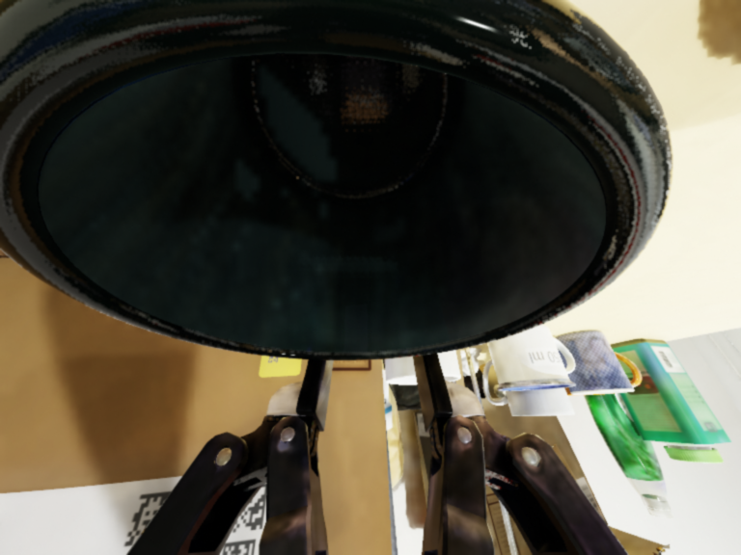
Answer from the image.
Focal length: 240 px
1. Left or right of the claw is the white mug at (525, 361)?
right
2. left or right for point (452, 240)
right
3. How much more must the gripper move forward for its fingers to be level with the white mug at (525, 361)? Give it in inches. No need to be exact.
4
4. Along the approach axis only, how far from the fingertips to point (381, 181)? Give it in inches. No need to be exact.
2
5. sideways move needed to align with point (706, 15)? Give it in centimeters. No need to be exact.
right: 11
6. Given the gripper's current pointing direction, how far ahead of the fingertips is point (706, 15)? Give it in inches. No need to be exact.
2
